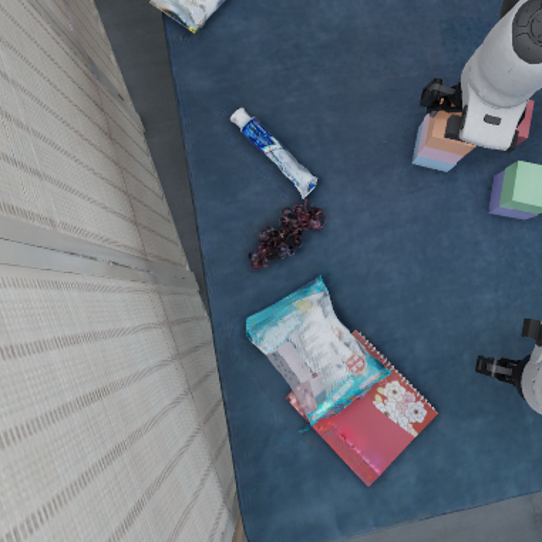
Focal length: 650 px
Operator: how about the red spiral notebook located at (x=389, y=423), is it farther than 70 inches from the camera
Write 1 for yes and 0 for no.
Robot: 0
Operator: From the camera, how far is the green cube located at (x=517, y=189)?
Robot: It's about 40.2 inches away.
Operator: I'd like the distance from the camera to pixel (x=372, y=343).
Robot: 45.5 inches from the camera.
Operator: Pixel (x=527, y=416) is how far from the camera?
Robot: That's 44.9 inches.
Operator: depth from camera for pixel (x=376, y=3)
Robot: 46.6 inches, roughly.
